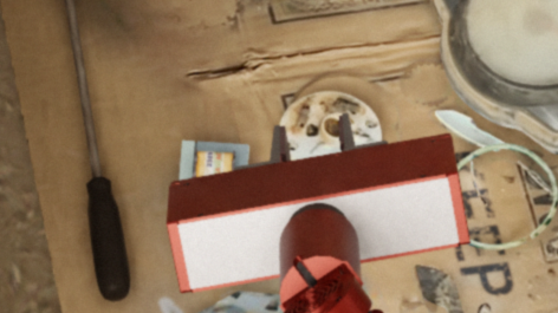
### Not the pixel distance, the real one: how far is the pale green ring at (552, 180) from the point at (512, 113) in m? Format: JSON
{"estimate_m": 0.05}

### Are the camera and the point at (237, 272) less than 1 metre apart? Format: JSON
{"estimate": false}

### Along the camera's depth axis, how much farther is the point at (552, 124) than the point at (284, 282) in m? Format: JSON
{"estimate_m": 0.43}

